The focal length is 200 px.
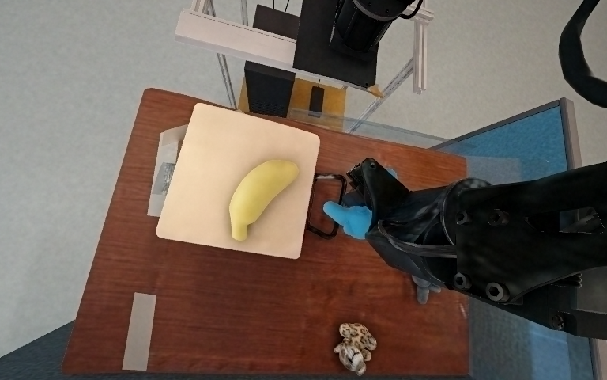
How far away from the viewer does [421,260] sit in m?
0.09

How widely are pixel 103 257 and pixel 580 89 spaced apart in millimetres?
448

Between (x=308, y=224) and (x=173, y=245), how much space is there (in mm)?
198

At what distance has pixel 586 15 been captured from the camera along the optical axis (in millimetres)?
90

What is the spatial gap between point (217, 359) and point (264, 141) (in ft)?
1.00

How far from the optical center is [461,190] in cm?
9.3

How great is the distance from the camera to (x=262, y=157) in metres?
0.23

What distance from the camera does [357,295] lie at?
333 mm

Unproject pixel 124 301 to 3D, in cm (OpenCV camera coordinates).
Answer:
(-24.0, 14.9, 27.2)

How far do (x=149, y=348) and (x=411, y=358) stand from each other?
39.1 cm

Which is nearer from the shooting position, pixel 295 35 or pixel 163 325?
pixel 163 325

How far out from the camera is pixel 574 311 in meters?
0.06

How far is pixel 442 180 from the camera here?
0.40 metres

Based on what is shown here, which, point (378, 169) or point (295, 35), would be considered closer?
point (378, 169)

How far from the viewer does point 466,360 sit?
351 millimetres

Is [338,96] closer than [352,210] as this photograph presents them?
No

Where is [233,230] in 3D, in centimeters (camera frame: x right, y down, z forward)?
(-6.9, 4.0, 20.1)

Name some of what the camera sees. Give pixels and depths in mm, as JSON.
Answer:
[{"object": "yellow banana", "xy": [266, 184], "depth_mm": 203}, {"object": "spotted plush toy", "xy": [355, 337], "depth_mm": 297}]
